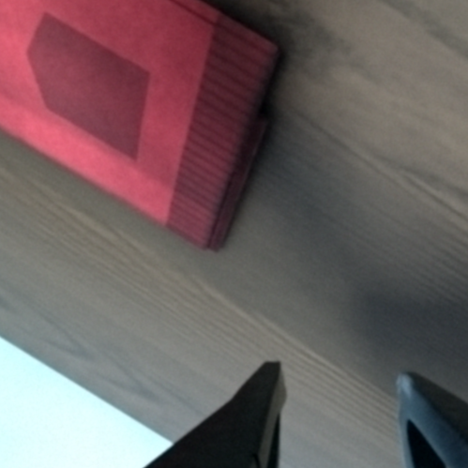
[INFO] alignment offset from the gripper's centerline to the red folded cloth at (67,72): 5.7in left, 3.1in up
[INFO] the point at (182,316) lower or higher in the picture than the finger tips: higher
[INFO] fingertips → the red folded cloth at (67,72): 9.9in
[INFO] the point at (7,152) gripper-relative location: 9.4in left, 0.6in up, 11.1in forward
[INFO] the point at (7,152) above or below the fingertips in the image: above
